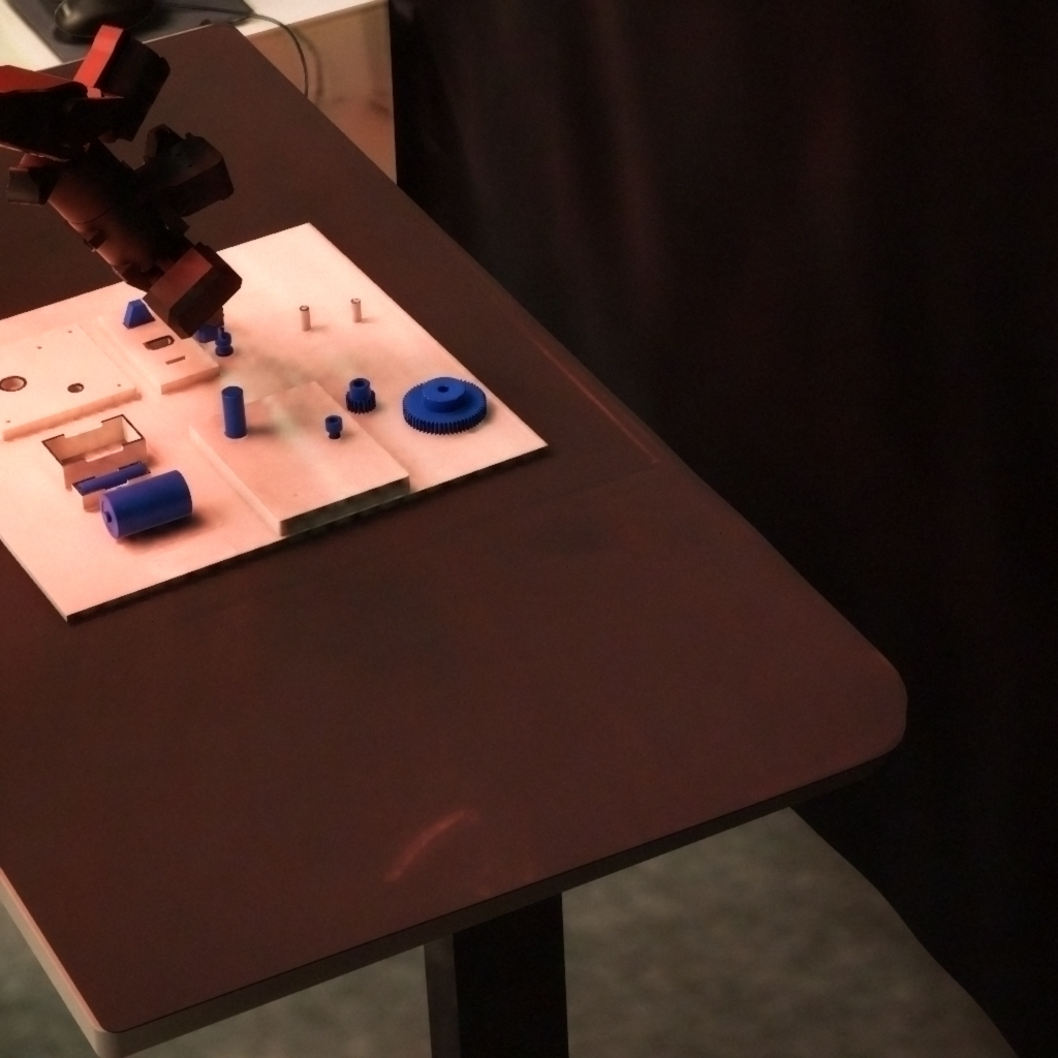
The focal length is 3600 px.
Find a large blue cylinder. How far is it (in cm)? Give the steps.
Pixel: (118, 506)
Edge pixels: (103, 518), (189, 490)
Size in pixels = sqrt((189 - 103)**2 + (518 - 490)**2) = 90 px
Actual size ~ 6.4 cm
Distance from the camera = focal length * actual size / size in pixels = 3600 * 6.4 / 90 = 256.0 cm
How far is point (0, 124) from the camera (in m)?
2.446
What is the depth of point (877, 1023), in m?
3.225
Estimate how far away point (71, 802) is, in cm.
232.5
